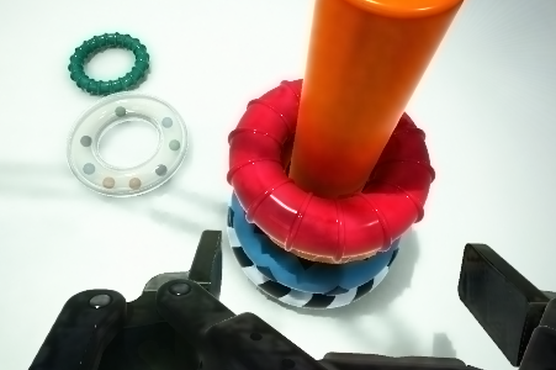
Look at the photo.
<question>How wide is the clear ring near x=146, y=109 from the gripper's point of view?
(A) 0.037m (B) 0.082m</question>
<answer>B</answer>
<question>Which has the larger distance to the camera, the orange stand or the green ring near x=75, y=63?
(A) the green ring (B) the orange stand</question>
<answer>A</answer>
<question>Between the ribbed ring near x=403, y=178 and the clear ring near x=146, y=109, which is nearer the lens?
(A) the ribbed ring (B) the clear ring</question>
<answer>A</answer>
